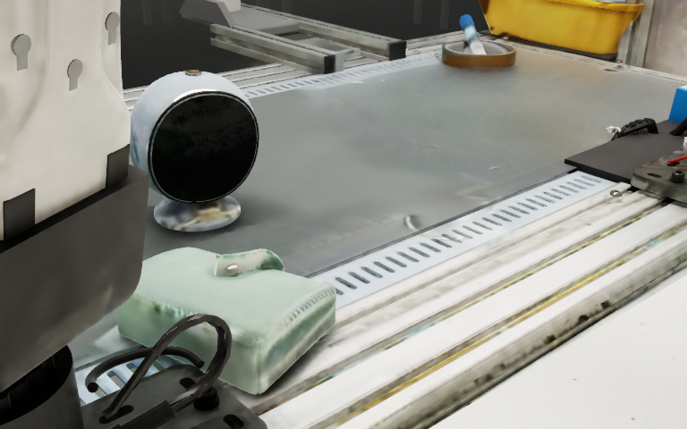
<question>Compute the depth of the blue-capped cylinder near (470, 31) in camera coordinates.
(a) 291.5 cm
(b) 104.2 cm
(c) 174.3 cm</question>
<answer>(b) 104.2 cm</answer>
<question>Compute the depth of the spot at (408, 276) in camera coordinates.
(a) 97.7 cm
(b) 378.0 cm
(c) 49.7 cm
(d) 192.2 cm</question>
<answer>(c) 49.7 cm</answer>
<question>Compute the depth of the spot at (611, 382) in camera coordinates.
(a) 20.0 cm
(b) 77.3 cm
(c) 151.9 cm
(d) 39.3 cm</question>
<answer>(d) 39.3 cm</answer>
<question>Compute the depth of the spot at (402, 281) in camera coordinates.
(a) 30.6 cm
(b) 19.1 cm
(c) 12.0 cm
(d) 48.8 cm</question>
<answer>(d) 48.8 cm</answer>
<question>Compute the depth of the spot at (585, 389) in camera coordinates.
(a) 13.5 cm
(b) 22.9 cm
(c) 38.7 cm</question>
<answer>(c) 38.7 cm</answer>
<question>Compute the depth of the spot at (626, 357) in camera coordinates.
(a) 23.0 cm
(b) 41.2 cm</question>
<answer>(b) 41.2 cm</answer>
<question>Of the spot at (41, 332) and the spot at (666, 71), which has the smaller depth?
(a) the spot at (41, 332)
(b) the spot at (666, 71)</question>
<answer>(a) the spot at (41, 332)</answer>
